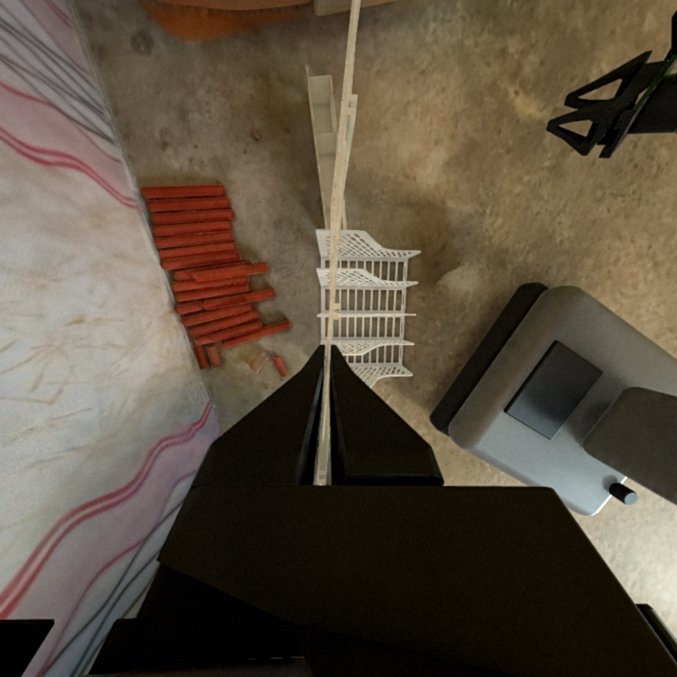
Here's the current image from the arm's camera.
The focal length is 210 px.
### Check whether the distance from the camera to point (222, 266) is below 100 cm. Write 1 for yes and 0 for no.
1

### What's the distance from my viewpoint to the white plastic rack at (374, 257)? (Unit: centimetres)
61.6 cm

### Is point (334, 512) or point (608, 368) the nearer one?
Point (334, 512)

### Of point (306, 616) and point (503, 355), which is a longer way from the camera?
Point (503, 355)

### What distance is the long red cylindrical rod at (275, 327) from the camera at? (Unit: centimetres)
62.1 cm

